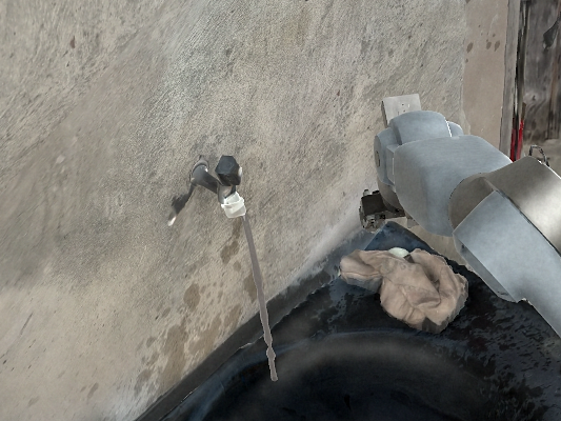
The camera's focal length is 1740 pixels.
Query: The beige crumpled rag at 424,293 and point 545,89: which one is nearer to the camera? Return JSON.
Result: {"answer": "beige crumpled rag at 424,293"}
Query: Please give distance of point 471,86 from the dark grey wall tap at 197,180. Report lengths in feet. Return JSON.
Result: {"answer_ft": 2}
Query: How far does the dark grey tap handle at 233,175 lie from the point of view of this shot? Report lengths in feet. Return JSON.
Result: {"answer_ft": 6}
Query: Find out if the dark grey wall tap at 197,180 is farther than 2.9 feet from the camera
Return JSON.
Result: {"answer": true}
